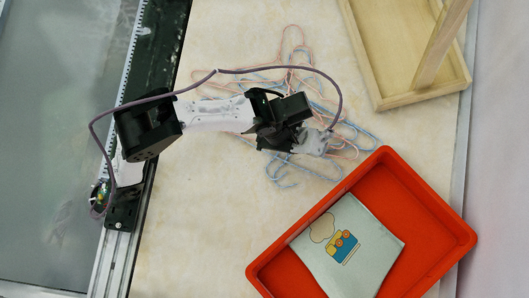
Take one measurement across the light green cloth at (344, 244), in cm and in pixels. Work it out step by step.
Actual size ≈ 20.6 cm
Endpoints: (320, 216), (380, 286)
Size in the image = √((380 − 320)² + (286 − 216)²) = 92 px
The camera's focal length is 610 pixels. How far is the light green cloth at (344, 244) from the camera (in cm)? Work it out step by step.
Depth = focal length × actual size ÷ size in the image = 610 × 20.6 ÷ 92 = 136.6 cm
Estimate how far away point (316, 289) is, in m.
1.398
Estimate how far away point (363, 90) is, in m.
1.526
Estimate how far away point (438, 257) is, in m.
1.411
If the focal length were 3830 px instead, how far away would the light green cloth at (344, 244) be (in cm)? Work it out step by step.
Depth = focal length × actual size ÷ size in the image = 3830 × 20.6 ÷ 92 = 857.6 cm
